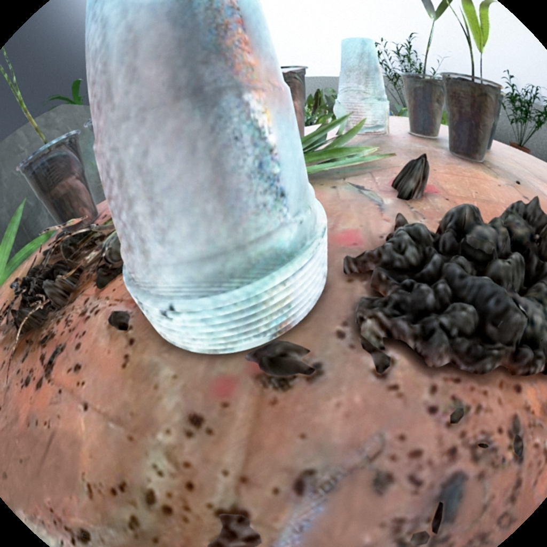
### depth of the planted cup located at (470, 138)
Give it in cm. No need to be exact.
About 16 cm.

### Work out whether the small clod located at (405, 181) or the spot at pixel (248, 341) is the more distant one.
The small clod located at (405, 181).

### Tell which is farther away: the spot at pixel (318, 295) or the spot at pixel (201, 28).
The spot at pixel (318, 295).

